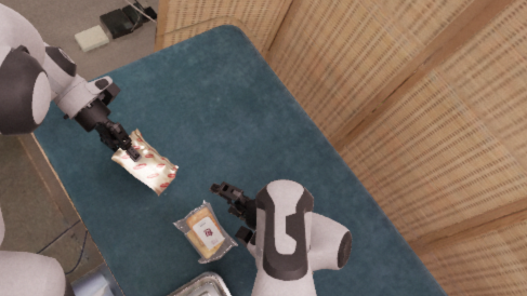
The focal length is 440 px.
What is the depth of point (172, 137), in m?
1.214
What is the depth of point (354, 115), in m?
1.637
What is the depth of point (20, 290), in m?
0.638
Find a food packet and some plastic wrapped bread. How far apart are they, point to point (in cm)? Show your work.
Food packet: at (144, 171), depth ≈ 103.8 cm
Plastic wrapped bread: at (199, 232), depth ≈ 107.0 cm
Offset across the image ≈ 20.1 cm
Depth offset = 107.0 − 103.8 = 3.2 cm
Distance = √(offset across the image² + depth offset²) = √(20.1² + 3.2²) = 20.4 cm
